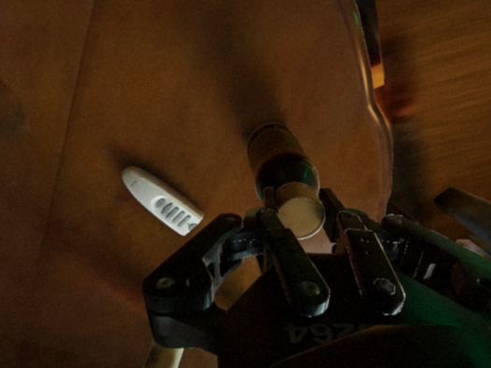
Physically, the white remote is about 13 cm in length.
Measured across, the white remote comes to 5 cm.
